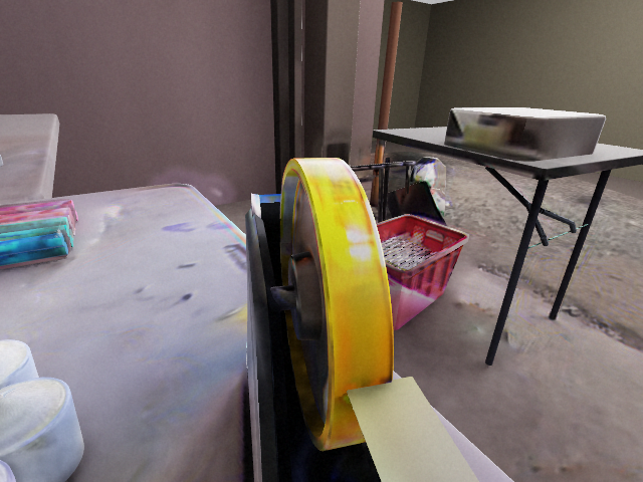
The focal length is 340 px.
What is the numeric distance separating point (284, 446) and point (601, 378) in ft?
5.17

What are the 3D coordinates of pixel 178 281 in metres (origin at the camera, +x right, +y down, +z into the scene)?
(-0.123, 0.035, 0.295)

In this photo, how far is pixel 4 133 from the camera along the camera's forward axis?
954mm

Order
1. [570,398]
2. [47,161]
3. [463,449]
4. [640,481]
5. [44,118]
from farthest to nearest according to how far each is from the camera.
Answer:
1. [44,118]
2. [570,398]
3. [640,481]
4. [47,161]
5. [463,449]

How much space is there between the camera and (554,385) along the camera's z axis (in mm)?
1196

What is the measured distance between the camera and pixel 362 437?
0.285 ft

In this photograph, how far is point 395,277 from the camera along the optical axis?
1.25 metres

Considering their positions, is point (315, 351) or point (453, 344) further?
point (453, 344)

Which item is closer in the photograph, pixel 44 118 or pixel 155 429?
pixel 155 429

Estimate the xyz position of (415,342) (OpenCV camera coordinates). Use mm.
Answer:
(368, 399, 1348)

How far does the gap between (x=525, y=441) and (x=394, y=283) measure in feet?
1.97

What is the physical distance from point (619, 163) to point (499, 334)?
25.26 inches

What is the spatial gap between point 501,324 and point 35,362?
1.26 m

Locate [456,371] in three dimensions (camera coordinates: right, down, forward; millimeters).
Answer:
(485, 467, 1235)

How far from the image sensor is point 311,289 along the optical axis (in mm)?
103

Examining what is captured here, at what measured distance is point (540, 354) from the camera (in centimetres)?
132.4

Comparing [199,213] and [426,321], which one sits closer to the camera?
[199,213]

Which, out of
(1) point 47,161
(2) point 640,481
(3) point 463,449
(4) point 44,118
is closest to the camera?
(3) point 463,449

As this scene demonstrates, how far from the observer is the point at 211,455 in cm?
16.1

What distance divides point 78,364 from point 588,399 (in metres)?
1.47

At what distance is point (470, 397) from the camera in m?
1.14

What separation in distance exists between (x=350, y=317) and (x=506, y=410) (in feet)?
4.24

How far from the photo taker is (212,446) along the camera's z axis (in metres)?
0.17
